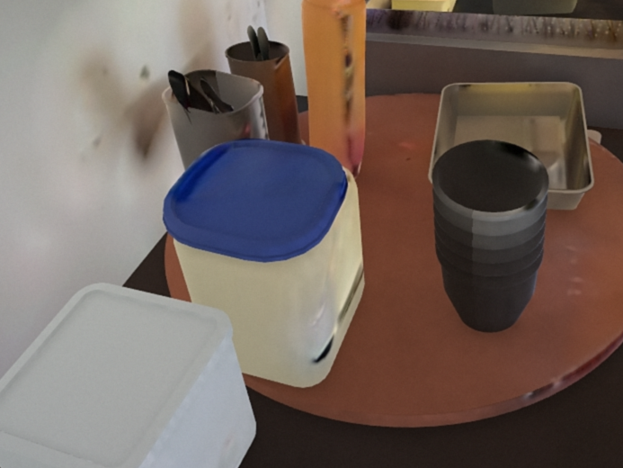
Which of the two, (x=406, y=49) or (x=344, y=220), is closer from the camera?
(x=344, y=220)

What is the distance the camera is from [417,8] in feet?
3.657

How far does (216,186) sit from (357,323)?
218 millimetres

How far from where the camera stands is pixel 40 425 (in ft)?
1.792

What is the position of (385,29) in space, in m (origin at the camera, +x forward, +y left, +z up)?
(1.107, -0.116, 0.322)

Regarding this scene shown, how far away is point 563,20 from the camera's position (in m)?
0.991

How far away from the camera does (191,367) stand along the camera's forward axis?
0.568m

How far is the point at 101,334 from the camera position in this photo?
612mm

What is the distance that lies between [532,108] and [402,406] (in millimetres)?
545

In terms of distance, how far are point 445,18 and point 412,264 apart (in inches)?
17.29

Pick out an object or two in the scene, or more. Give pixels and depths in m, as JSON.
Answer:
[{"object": "black utensil", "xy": [191, 93], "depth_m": 0.793}]

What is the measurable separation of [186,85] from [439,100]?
452 mm

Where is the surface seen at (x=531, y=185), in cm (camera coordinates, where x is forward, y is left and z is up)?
(67.4, -21.2, 4.6)

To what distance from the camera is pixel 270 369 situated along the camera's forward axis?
0.692 metres

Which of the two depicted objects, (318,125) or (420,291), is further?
(318,125)

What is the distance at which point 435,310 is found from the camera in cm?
76.0

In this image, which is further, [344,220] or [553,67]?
[553,67]

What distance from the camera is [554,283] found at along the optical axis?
30.32 inches
